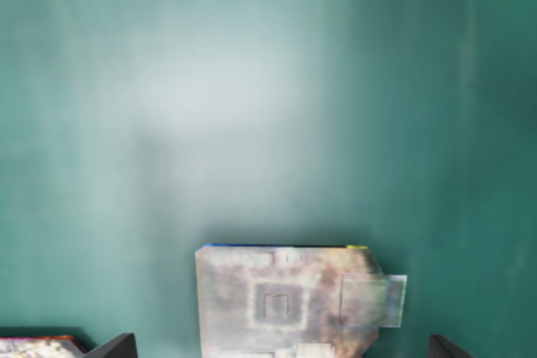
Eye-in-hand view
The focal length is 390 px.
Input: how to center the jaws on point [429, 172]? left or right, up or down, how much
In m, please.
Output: Right by 0.04 metres and up by 0.04 metres
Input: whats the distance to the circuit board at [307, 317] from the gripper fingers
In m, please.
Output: 0.02 metres
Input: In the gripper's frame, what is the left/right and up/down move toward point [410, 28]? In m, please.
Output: Right by 0.03 metres and up by 0.08 metres
